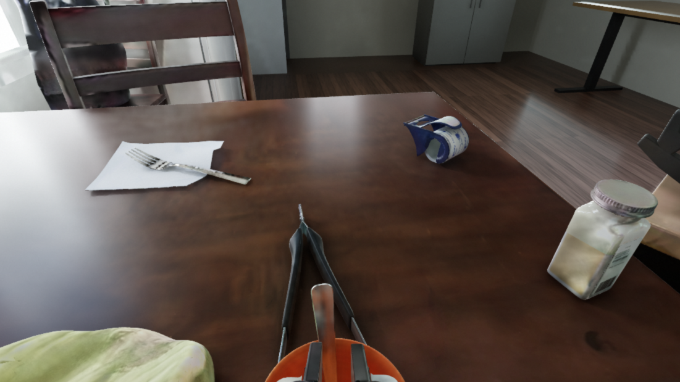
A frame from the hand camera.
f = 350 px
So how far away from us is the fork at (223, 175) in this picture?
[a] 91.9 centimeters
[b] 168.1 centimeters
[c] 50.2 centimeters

c

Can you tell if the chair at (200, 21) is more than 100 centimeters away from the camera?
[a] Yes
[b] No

b

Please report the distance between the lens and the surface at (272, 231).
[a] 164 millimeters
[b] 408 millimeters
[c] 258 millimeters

b

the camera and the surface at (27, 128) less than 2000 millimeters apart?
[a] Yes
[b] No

a

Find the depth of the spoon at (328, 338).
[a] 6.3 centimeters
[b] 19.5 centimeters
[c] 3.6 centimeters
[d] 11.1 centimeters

b

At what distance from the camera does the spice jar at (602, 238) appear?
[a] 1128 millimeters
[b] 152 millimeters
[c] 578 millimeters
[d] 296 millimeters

d

